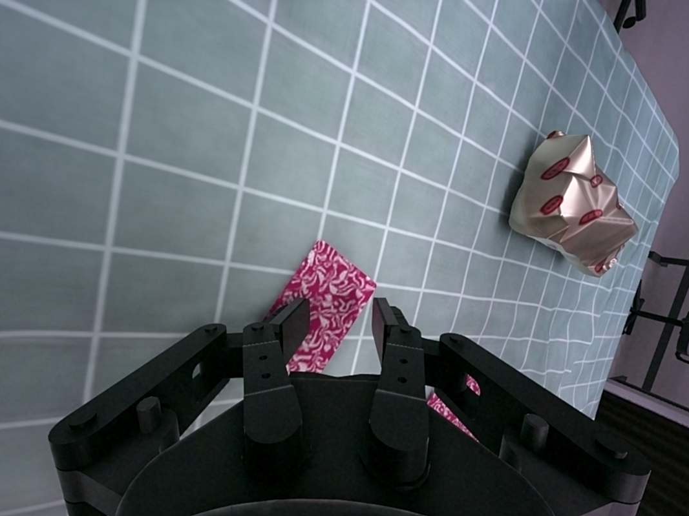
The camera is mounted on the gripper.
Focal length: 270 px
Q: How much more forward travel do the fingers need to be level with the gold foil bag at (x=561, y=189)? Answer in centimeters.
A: 7.5cm
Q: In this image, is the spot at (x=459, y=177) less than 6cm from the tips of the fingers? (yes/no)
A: no
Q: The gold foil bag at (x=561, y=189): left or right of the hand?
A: right
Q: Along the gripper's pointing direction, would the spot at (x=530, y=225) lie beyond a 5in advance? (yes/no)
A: no
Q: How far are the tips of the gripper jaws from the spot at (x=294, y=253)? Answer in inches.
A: 1.7in
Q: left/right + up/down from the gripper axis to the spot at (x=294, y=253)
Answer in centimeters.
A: left 2.6cm / up 3.5cm
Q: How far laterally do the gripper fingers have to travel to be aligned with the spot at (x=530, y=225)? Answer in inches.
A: right 5.9in
